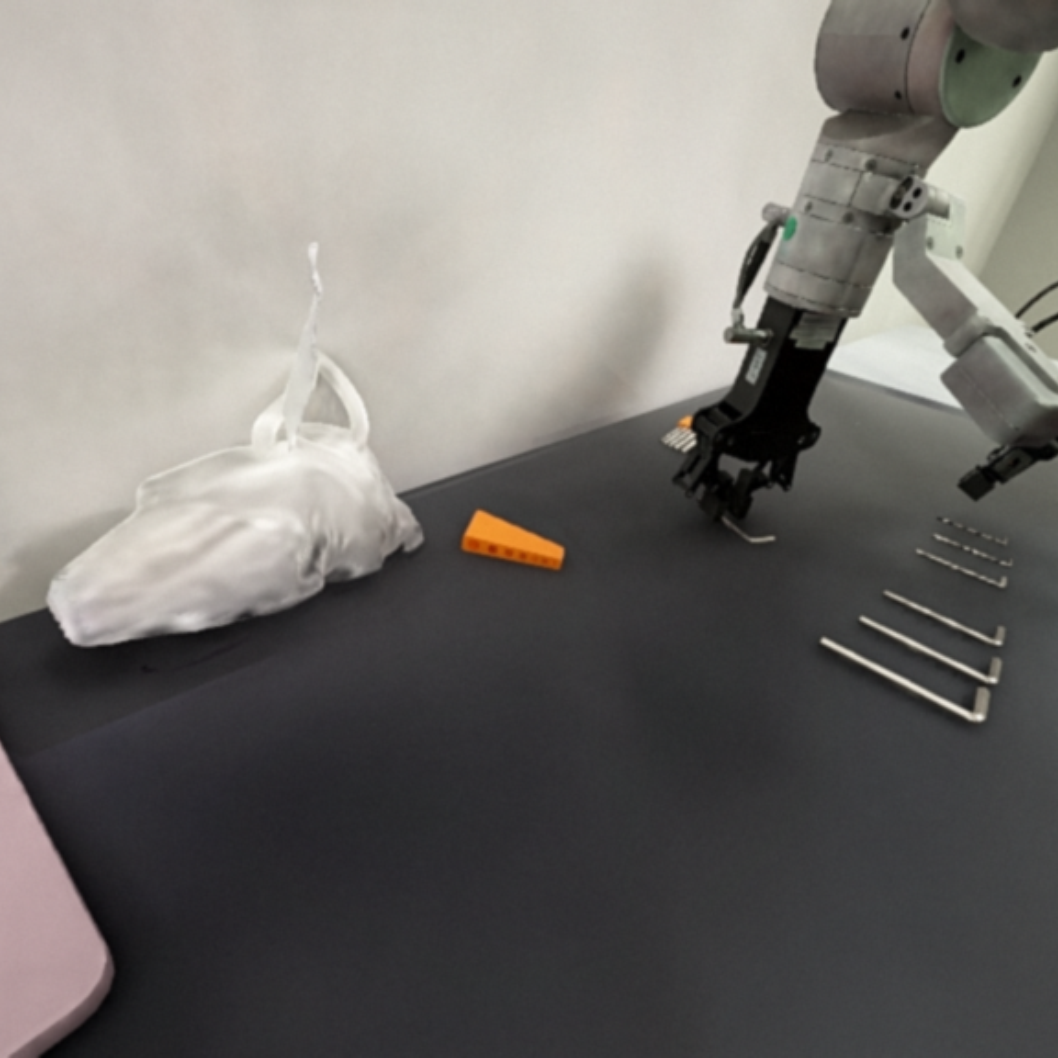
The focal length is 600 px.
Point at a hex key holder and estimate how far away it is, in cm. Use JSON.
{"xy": [498, 540], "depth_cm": 34.1}
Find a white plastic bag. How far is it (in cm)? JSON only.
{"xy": [269, 506], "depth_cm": 23.9}
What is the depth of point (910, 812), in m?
0.24
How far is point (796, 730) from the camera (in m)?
0.27
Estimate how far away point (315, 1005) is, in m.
0.15
